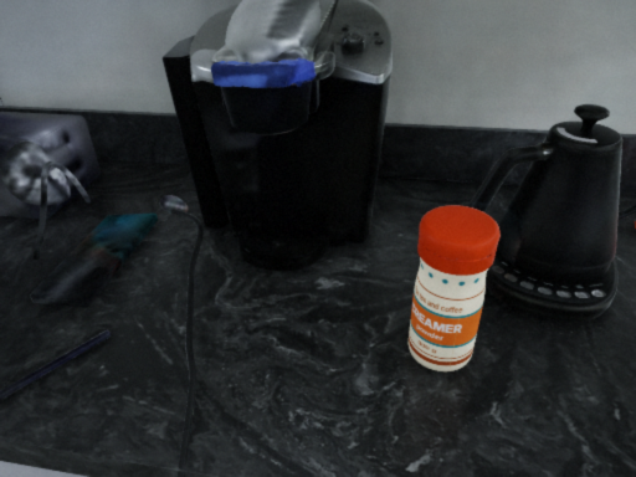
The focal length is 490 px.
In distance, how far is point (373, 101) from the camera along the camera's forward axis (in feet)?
1.946

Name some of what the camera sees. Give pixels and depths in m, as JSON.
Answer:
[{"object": "black electric kettle", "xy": [553, 235], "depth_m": 0.586}, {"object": "dark blue pen", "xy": [86, 347], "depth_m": 0.569}, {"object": "creamer bottle", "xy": [446, 347], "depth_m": 0.508}]

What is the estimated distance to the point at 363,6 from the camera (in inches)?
24.92

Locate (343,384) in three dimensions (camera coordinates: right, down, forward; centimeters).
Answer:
(2.7, 15.5, 52.4)

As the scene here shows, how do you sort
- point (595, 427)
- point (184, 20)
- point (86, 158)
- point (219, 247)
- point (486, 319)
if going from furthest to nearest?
point (86, 158) > point (184, 20) > point (219, 247) > point (486, 319) > point (595, 427)

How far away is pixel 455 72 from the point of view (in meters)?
0.801

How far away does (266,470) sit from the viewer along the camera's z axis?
0.447 metres

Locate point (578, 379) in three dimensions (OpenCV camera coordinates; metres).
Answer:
(0.275, 0.149, 0.523)

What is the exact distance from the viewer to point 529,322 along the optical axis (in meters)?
0.594

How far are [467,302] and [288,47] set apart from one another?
0.314 m

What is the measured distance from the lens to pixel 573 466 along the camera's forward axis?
44.3 centimetres

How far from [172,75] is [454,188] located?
1.653ft

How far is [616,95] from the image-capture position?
776 millimetres

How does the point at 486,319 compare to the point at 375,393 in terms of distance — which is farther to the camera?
the point at 486,319

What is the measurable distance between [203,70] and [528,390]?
0.464 metres

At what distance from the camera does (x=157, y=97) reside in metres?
0.922

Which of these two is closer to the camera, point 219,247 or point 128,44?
point 219,247

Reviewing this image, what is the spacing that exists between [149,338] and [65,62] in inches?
24.26
